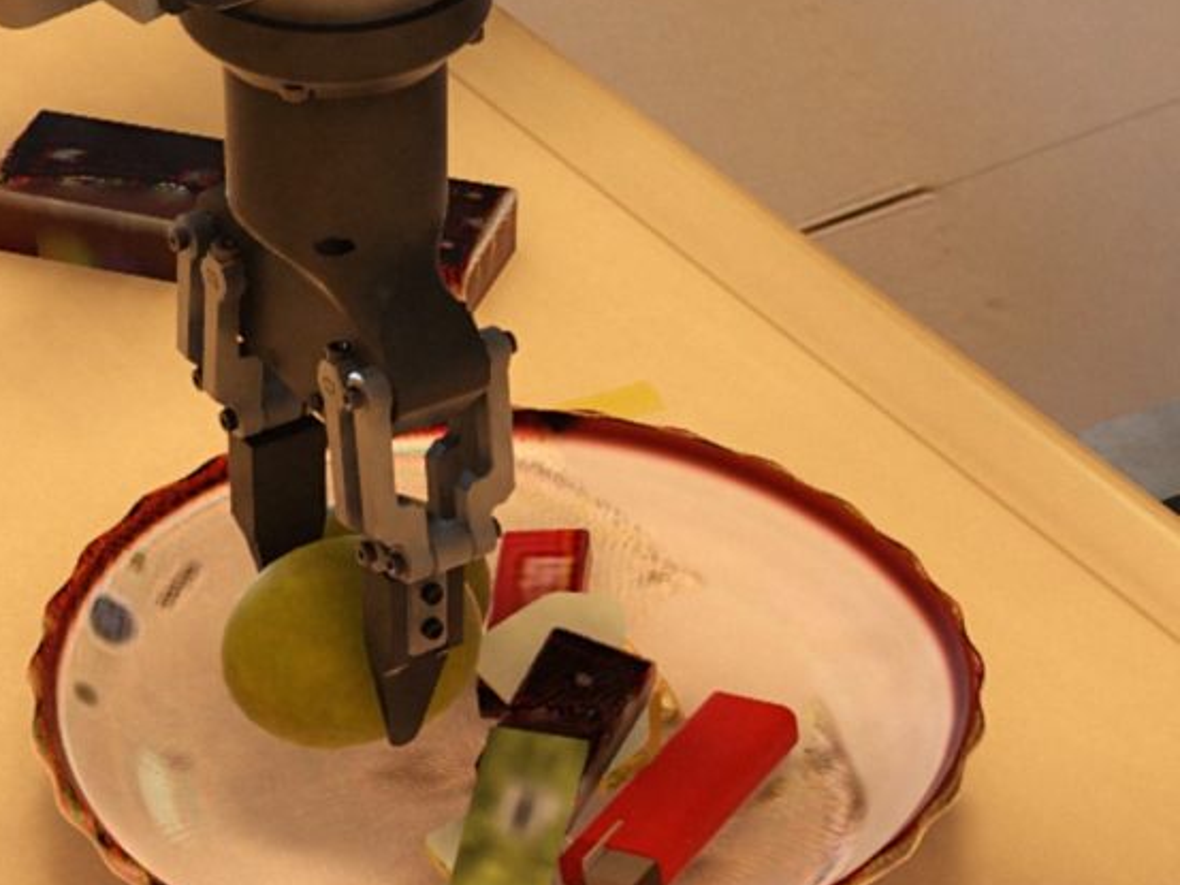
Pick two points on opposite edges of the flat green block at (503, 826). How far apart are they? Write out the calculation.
Actual size ≈ 2.4 cm
Edges: (465, 816), (563, 842)
Size in pixels = √((563 − 465)² + (842 − 816)²) = 101 px
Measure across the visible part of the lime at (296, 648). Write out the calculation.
Actual size ≈ 4.6 cm
Edges: (285, 556), (310, 750)
Size in pixels = √((310 − 285)² + (750 − 556)²) = 196 px
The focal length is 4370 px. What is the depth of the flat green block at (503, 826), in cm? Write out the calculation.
Depth = focal length × actual size ÷ size in pixels = 4370 × 2.4 ÷ 101 = 103.8 cm
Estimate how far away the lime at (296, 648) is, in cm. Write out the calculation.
Depth = focal length × actual size ÷ size in pixels = 4370 × 4.6 ÷ 196 = 102.6 cm
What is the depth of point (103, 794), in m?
1.054
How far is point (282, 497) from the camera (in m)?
1.046
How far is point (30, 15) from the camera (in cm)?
87.2
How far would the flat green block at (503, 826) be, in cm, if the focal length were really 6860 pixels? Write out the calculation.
Depth = focal length × actual size ÷ size in pixels = 6860 × 2.4 ÷ 101 = 163.0 cm
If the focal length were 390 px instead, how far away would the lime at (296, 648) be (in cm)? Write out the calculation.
Depth = focal length × actual size ÷ size in pixels = 390 × 4.6 ÷ 196 = 9.2 cm
